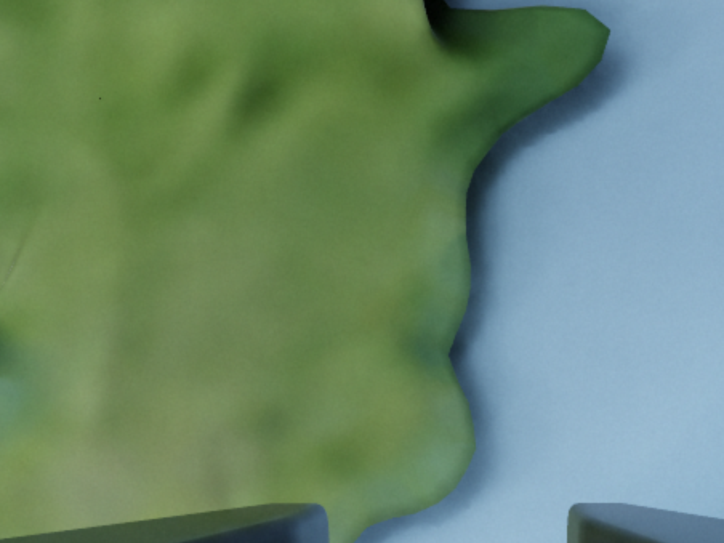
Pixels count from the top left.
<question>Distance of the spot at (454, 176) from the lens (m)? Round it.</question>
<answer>Roughly 0.15 meters.</answer>
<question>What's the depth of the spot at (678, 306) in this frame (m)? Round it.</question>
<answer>Roughly 0.15 meters.</answer>
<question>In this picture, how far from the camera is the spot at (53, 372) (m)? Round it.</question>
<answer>Roughly 0.17 meters.</answer>
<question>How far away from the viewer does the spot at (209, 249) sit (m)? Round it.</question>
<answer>Roughly 0.16 meters.</answer>
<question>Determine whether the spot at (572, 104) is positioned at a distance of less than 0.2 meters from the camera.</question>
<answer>Yes.</answer>
